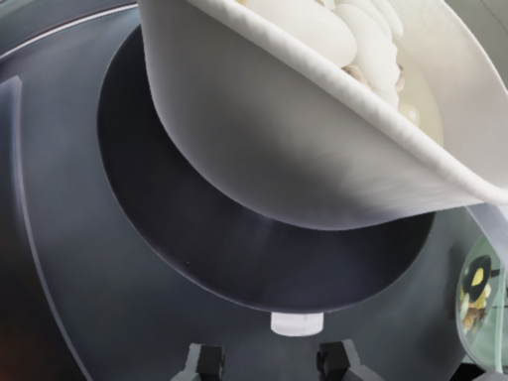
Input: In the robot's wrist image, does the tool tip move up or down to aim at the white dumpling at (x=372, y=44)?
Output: Up.
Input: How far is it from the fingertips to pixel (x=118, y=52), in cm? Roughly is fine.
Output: Approximately 19 centimetres.
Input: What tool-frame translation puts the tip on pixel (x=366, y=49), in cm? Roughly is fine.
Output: 3 centimetres to the right, then 13 centimetres up, then 2 centimetres forward.
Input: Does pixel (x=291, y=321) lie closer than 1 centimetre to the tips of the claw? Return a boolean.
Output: False
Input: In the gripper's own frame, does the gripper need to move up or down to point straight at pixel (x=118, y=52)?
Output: Up.
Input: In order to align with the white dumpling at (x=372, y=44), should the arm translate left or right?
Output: Right.
